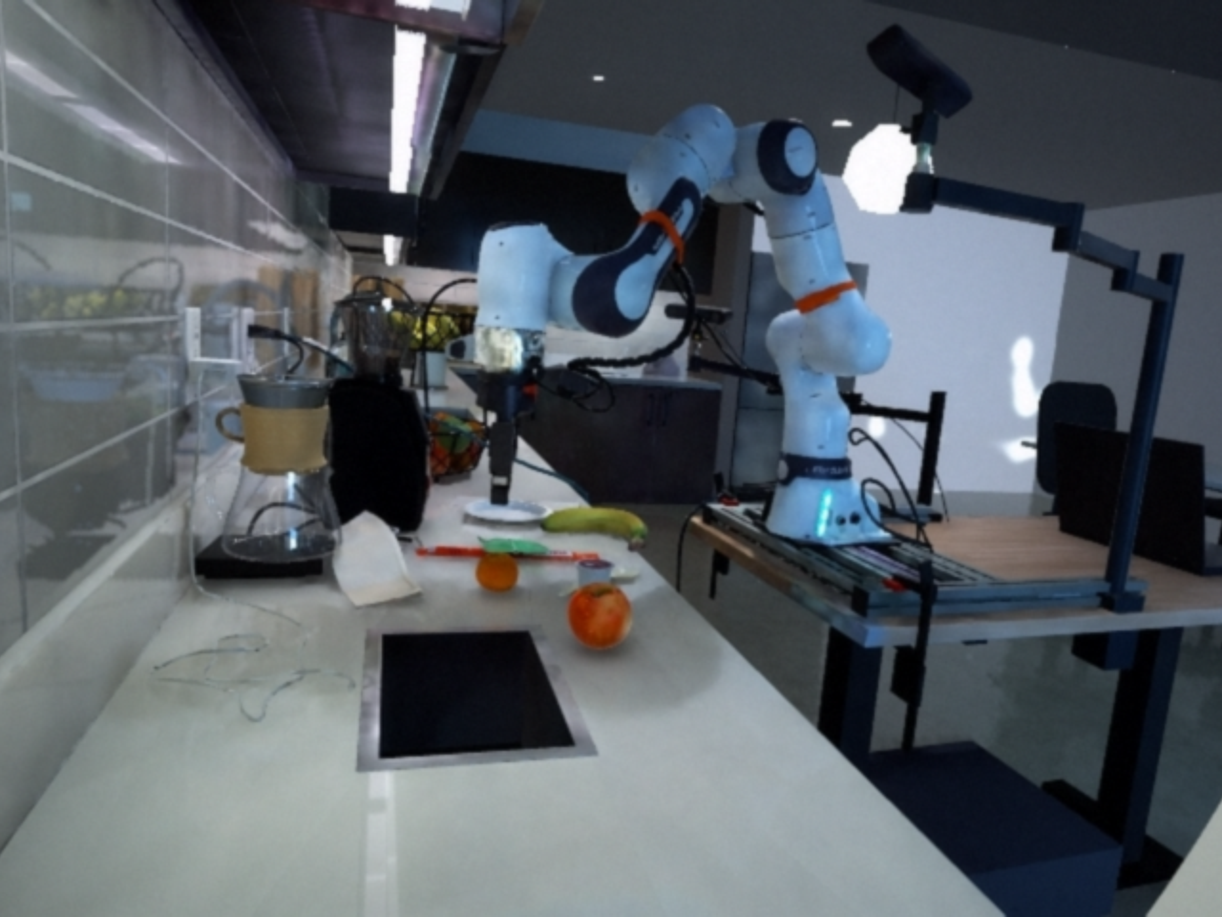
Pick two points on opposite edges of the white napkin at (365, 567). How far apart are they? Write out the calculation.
Physical size ≈ 8.4 cm
Opposite edges: (338, 582), (400, 550)
Apparent size = √((400 - 338)² + (582 - 550)²) = 70 px
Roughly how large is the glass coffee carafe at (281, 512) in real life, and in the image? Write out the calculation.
Physical size ≈ 15.6 cm
Opposite edges: (212, 512), (337, 512)
Apparent size = 337 - 212 = 125 px
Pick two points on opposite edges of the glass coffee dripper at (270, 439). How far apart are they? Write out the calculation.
Physical size ≈ 7.3 cm
Opposite edges: (269, 469), (272, 408)
Apparent size = √((272 - 269)² + (469 - 408)²) = 61 px
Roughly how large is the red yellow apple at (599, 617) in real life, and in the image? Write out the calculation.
Physical size ≈ 6.8 cm
Opposite edges: (599, 583), (599, 649)
Apparent size = 649 - 583 = 66 px
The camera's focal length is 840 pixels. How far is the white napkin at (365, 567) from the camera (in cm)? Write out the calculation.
Distance from the camera = focal length · physical size / apparent size = 840 · 8.4 / 70 = 100.8 cm
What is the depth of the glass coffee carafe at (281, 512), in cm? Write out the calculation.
Distance from the camera = focal length · physical size / apparent size = 840 · 15.6 / 125 = 104.8 cm
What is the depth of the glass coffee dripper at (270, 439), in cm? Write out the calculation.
Distance from the camera = focal length · physical size / apparent size = 840 · 7.3 / 61 = 100.5 cm
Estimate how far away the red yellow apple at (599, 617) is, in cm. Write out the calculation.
Distance from the camera = focal length · physical size / apparent size = 840 · 6.8 / 66 = 86.5 cm
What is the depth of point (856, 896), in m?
0.53
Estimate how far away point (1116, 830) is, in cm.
187.7
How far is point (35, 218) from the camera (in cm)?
56.2
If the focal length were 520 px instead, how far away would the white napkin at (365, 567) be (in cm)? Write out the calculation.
Distance from the camera = focal length · physical size / apparent size = 520 · 8.4 / 70 = 62.4 cm
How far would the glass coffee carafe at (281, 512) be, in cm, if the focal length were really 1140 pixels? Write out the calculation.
Distance from the camera = focal length · physical size / apparent size = 1140 · 15.6 / 125 = 142.3 cm
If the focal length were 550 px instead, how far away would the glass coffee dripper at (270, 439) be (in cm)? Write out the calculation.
Distance from the camera = focal length · physical size / apparent size = 550 · 7.3 / 61 = 65.8 cm
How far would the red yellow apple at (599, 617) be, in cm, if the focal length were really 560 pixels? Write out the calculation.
Distance from the camera = focal length · physical size / apparent size = 560 · 6.8 / 66 = 57.7 cm
